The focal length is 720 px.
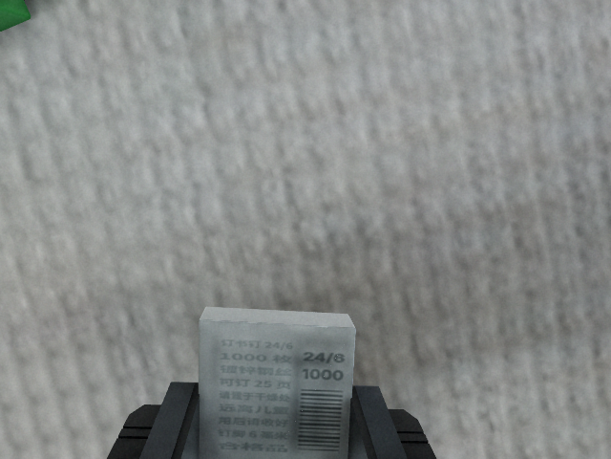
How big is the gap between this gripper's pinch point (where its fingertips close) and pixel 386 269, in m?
0.060

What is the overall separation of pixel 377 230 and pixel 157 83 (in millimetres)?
67

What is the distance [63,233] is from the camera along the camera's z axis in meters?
0.188

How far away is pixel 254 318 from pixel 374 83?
7.2cm

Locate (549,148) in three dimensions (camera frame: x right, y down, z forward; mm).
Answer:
(62, -21, 184)

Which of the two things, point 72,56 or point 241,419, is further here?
point 72,56

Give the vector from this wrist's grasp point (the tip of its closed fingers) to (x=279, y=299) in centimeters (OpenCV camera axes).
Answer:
(0.0, -2.5, 4.3)

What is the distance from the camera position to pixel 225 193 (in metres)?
0.187

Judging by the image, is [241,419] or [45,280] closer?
[241,419]

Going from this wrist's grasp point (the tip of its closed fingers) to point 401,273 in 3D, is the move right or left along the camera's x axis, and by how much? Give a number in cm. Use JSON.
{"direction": "right", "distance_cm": 3.2}

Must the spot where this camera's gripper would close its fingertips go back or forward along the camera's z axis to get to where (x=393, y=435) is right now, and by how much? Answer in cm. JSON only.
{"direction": "back", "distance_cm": 2.1}

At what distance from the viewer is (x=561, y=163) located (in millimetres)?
185

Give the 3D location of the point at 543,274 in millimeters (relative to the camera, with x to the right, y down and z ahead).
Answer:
(62, 12, 190)

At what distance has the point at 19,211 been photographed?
186 millimetres

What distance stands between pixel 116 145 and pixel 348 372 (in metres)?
0.086

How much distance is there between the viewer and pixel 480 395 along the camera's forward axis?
19.6cm

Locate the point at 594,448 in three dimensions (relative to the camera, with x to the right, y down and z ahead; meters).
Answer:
(0.079, 0.060, 0.199)

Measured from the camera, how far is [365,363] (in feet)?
0.637

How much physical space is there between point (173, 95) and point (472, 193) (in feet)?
0.263

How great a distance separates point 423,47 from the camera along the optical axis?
18.0 cm

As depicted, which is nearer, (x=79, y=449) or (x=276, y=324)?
(x=276, y=324)

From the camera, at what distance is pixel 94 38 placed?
0.179 meters

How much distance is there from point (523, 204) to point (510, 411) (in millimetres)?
57

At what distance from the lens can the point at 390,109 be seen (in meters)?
0.183
